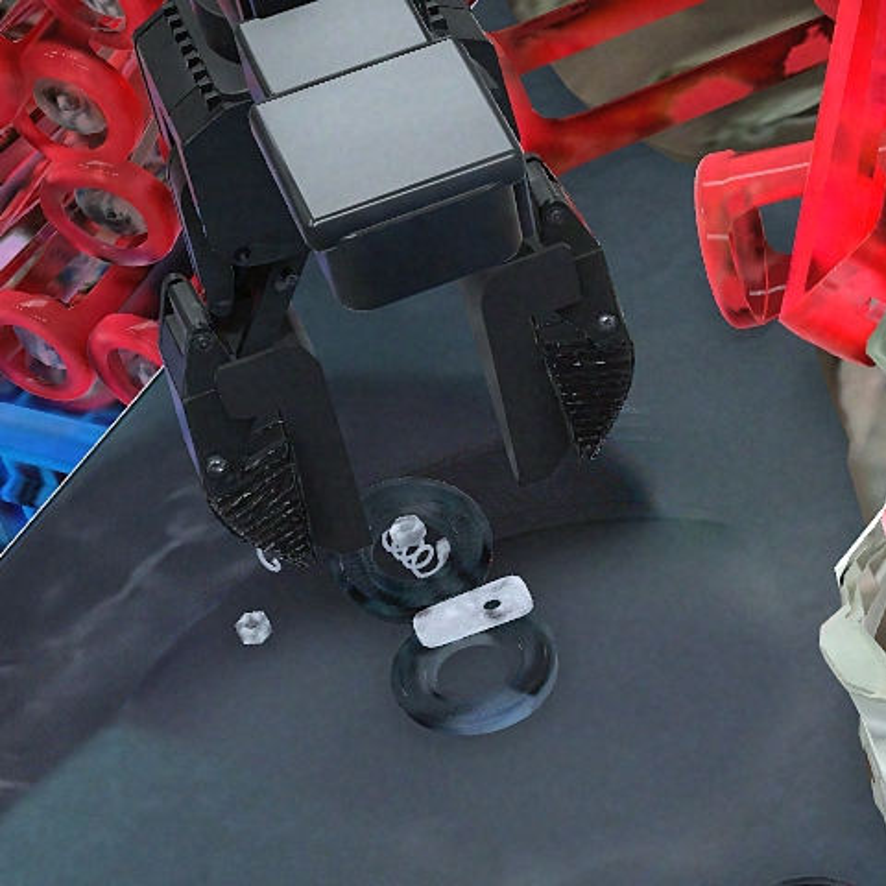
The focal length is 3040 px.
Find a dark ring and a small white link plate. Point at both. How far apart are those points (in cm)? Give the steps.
Dark ring: pixel (473, 530), depth: about 89.3 cm
Small white link plate: pixel (434, 622), depth: about 86.7 cm
Difference in the image plane: about 2.7 cm
Depth difference = 89.3 - 86.7 = 2.6 cm
Total distance = sqrt(difference in the image plane^2 + depth difference^2) = sqrt(2.7^2 + 2.6^2) = 3.7 cm
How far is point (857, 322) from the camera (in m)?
0.840
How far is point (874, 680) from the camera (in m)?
0.742
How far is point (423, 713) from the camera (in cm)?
84.5
